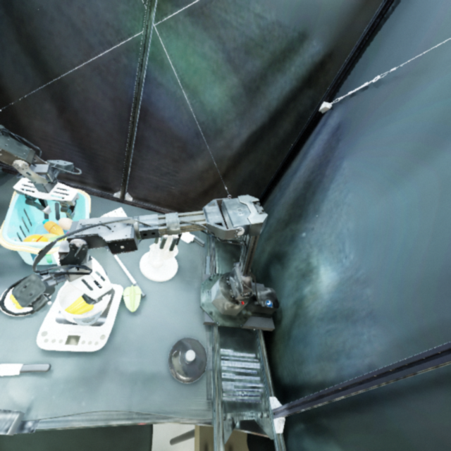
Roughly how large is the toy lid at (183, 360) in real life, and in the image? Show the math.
Real size ≈ 11.3 cm
Endpoints: (167, 360), (207, 360)
Size in the image = 207 - 167 = 40 px
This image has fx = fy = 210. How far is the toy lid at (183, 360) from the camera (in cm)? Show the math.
Depth = focal length · real size / size in the image = 210 · 11.3 / 40 = 59.3 cm
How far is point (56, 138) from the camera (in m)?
0.77
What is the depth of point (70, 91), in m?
0.68
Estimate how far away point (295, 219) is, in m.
0.78
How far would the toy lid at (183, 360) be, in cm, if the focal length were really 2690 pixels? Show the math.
Depth = focal length · real size / size in the image = 2690 · 11.3 / 40 = 759.9 cm
